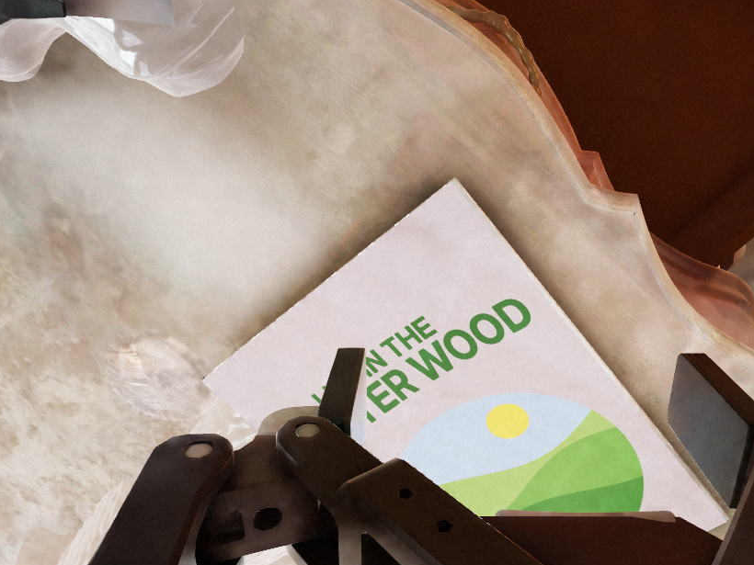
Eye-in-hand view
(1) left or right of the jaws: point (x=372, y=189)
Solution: left
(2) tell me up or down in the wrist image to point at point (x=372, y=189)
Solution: up
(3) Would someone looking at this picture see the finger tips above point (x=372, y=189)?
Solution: no
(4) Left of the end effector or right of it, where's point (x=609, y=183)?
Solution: right
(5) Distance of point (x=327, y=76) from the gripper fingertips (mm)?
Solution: 149 millimetres
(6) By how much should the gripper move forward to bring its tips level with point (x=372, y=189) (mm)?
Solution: 114 millimetres
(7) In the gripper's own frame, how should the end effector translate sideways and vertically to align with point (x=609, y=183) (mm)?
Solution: right: 86 millimetres, up: 19 millimetres
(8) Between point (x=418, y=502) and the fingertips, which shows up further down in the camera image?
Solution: point (x=418, y=502)
